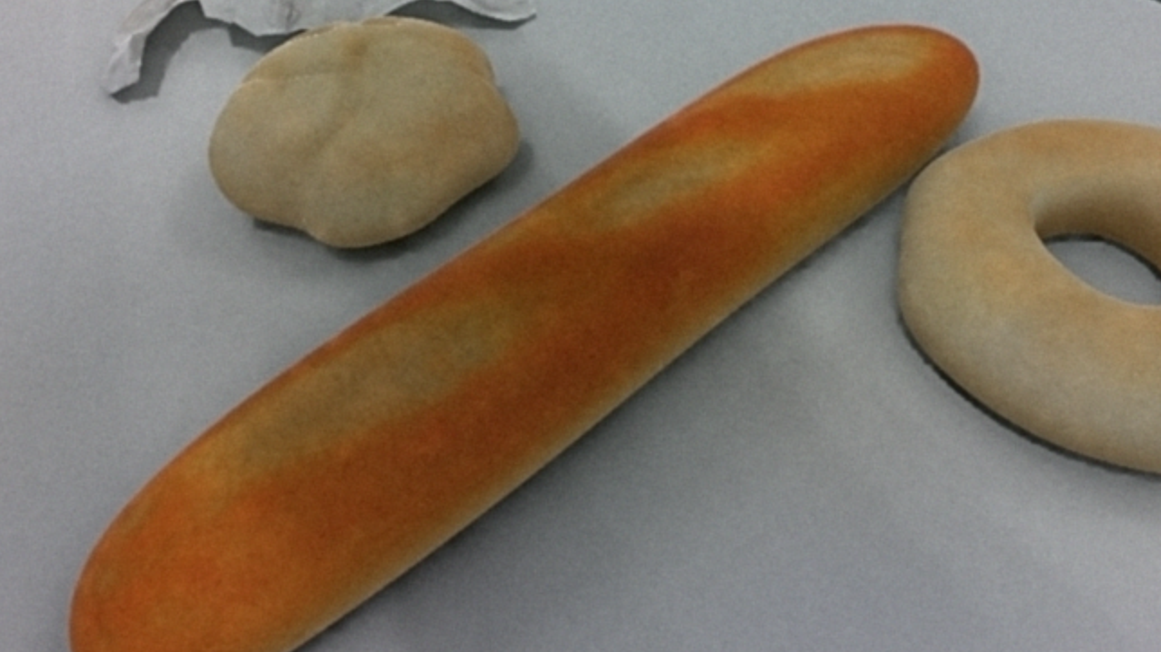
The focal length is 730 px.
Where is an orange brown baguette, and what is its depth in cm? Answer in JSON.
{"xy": [212, 587], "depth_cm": 13.3}
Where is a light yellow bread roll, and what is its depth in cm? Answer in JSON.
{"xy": [380, 89], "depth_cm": 22.5}
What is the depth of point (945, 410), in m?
0.181
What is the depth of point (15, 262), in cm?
24.2
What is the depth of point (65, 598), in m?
0.164
